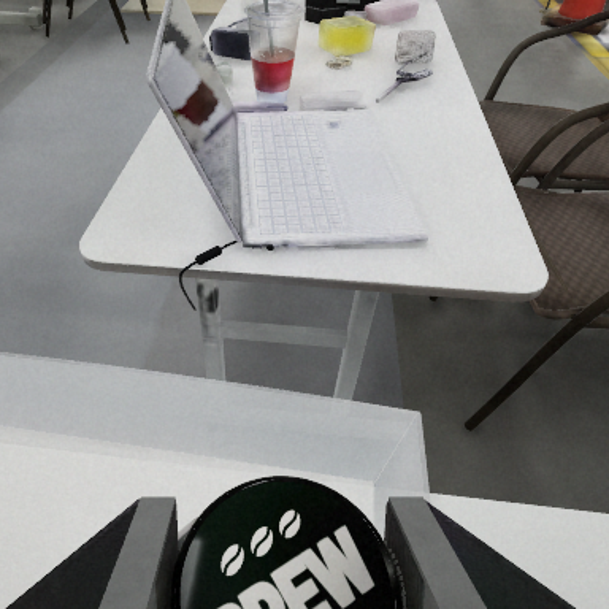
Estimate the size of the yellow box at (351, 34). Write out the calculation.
Physical span ≈ 12.5 cm
Opposite edges: (317, 39), (374, 32)
Apparent span = √((374 - 317)² + (39 - 32)²) = 57 px
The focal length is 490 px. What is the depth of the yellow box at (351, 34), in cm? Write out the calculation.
Distance from the camera = focal length × physical span / apparent span = 490 × 12.5 / 57 = 107.5 cm
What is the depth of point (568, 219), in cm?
113.5
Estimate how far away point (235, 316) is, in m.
1.471
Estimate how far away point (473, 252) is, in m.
0.626
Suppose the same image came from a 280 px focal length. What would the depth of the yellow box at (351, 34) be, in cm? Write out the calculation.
Distance from the camera = focal length × physical span / apparent span = 280 × 12.5 / 57 = 61.4 cm
